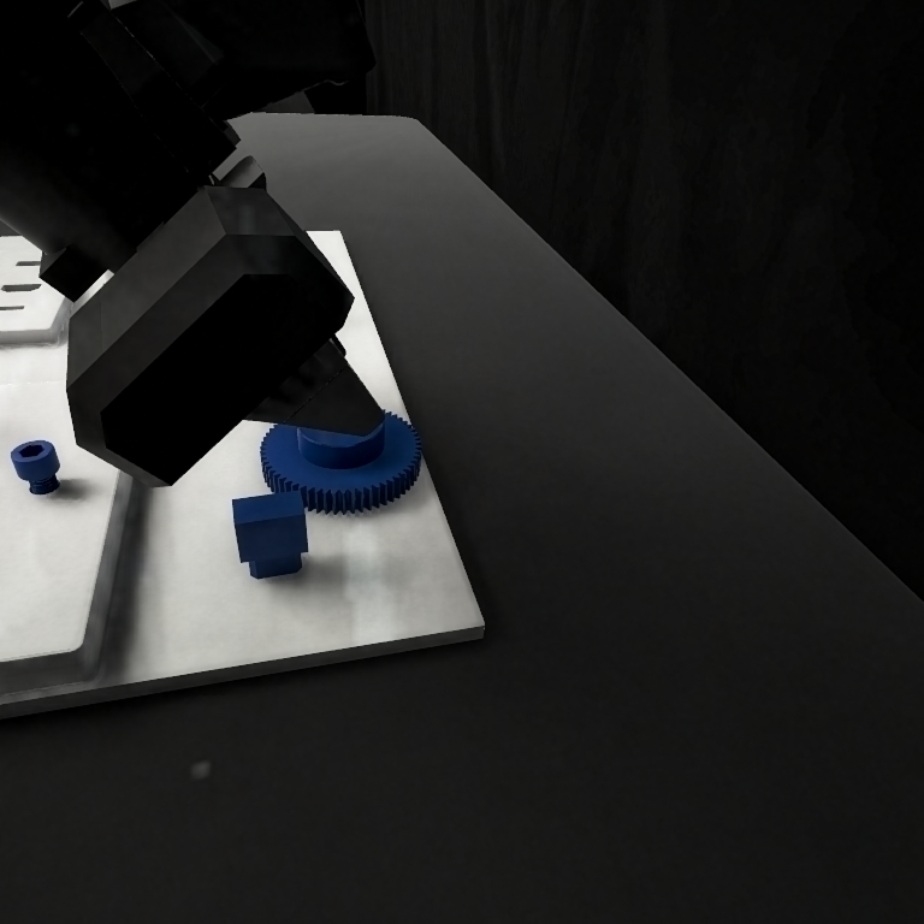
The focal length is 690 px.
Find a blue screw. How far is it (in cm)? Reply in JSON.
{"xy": [31, 458], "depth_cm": 22.3}
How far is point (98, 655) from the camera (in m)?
0.196
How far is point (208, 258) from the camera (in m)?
0.130
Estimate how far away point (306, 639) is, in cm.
20.7
